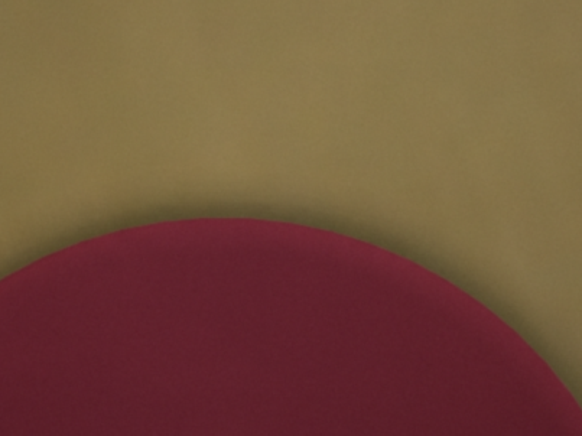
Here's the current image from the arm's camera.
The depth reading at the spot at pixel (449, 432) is 11.5 centimeters.
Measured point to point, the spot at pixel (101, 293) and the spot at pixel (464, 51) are 4.7 centimeters apart.
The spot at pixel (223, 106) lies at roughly 12.1 centimeters from the camera.
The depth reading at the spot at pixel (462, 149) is 12.3 centimeters.
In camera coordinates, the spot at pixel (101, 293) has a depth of 11.4 centimeters.
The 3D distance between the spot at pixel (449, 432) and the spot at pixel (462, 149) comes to 3.1 centimeters.
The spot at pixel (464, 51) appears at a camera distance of 12.3 centimeters.
